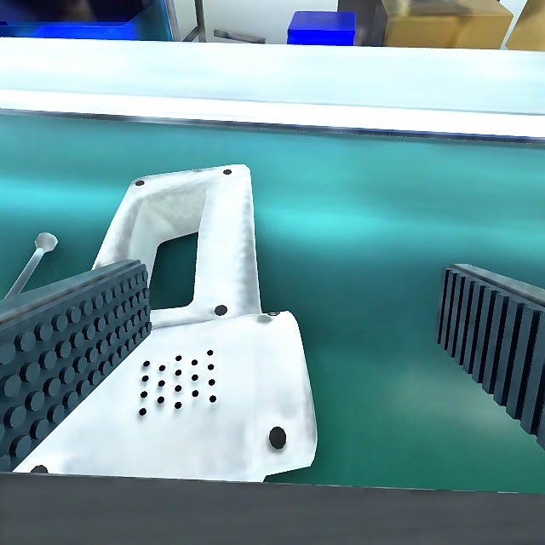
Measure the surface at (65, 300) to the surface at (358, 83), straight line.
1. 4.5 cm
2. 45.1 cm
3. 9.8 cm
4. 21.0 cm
2.

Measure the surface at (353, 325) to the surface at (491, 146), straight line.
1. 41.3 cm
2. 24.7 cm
2.

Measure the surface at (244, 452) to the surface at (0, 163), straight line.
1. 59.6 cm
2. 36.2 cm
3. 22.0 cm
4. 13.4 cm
2.

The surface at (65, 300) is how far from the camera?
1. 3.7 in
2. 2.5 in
2.

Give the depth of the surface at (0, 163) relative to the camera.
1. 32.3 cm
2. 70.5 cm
1.

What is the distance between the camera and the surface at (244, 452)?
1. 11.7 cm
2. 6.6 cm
1.

